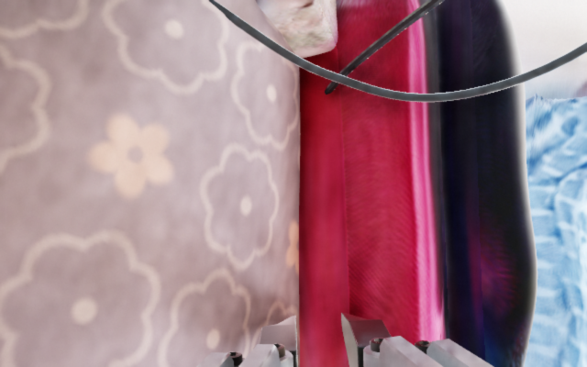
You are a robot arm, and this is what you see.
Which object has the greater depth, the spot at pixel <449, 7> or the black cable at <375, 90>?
spot at pixel <449, 7>
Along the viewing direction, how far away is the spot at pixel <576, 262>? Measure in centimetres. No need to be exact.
65
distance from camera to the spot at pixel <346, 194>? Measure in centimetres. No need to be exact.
23
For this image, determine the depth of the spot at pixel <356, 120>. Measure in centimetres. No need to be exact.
23
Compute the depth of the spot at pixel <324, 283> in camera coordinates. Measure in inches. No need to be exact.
9
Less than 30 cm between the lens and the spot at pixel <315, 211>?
Yes.
